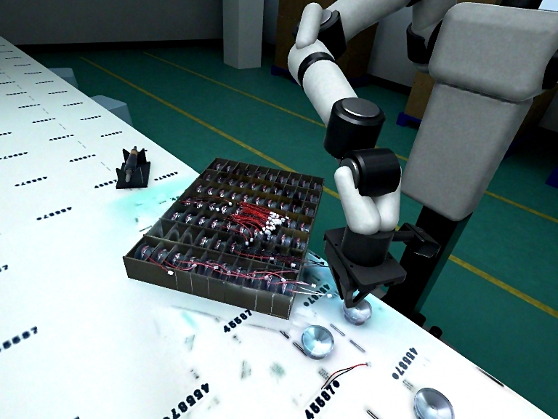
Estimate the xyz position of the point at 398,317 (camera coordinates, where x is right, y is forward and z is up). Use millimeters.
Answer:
(228, 618, -206)

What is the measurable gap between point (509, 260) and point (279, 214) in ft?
5.901

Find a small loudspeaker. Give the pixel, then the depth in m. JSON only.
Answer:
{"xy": [282, 287], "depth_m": 0.587}

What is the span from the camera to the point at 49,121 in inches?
47.62

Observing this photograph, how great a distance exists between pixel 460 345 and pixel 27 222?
5.326 feet

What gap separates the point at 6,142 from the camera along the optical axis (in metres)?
1.046

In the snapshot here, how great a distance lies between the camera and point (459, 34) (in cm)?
58.1

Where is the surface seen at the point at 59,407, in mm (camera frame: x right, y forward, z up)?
(-304, 448, -274)

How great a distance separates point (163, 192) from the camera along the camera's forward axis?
89.3cm

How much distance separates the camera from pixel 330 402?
1.584 feet

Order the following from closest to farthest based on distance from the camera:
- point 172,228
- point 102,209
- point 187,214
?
1. point 172,228
2. point 187,214
3. point 102,209

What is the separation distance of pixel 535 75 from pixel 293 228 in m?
0.508

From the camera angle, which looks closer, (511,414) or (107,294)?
(511,414)

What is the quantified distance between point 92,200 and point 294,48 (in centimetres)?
63.9

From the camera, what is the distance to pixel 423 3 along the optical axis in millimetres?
627

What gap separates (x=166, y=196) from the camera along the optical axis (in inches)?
34.52

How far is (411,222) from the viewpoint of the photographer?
2.135m

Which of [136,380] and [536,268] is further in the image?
[536,268]
